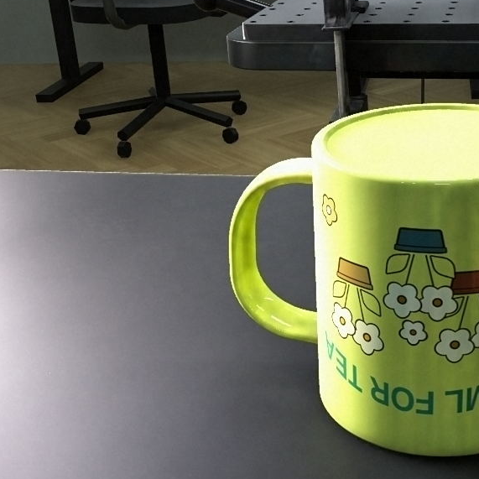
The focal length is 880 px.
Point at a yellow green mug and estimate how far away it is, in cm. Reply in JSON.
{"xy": [404, 265], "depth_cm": 26.0}
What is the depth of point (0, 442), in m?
0.305
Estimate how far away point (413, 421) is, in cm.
28.2
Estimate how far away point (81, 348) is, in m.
0.361
